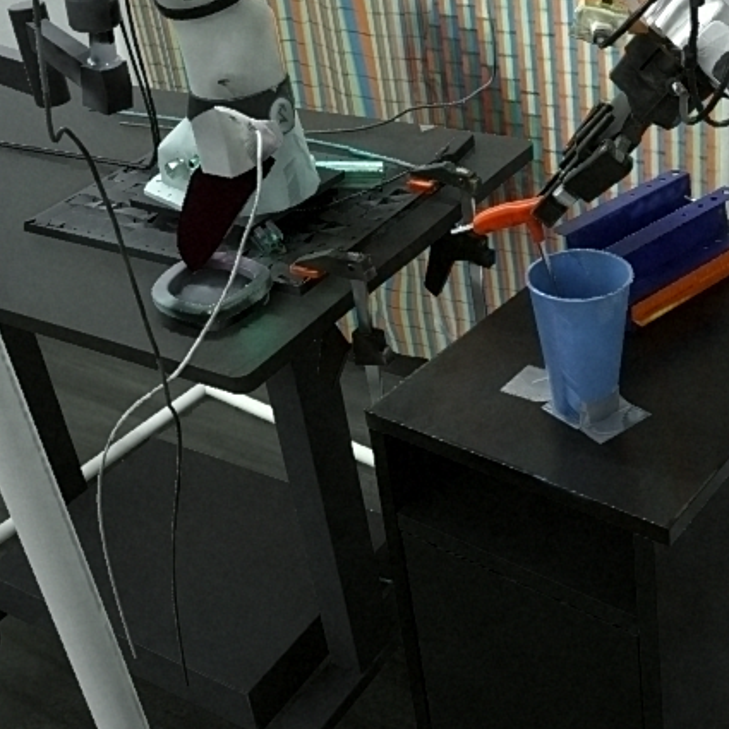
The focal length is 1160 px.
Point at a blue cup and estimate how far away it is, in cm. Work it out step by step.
Position in the image: (592, 371)
Opposite edges: (572, 250), (606, 395)
Apparent span = √((606 − 572)² + (395 − 250)²) = 149 px
Physical span ≈ 13.1 cm
Depth = focal length × physical span ÷ apparent span = 1160 × 13.1 ÷ 149 = 102.0 cm
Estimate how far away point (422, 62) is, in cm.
233.4
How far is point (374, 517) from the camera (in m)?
1.961
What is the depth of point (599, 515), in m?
0.933
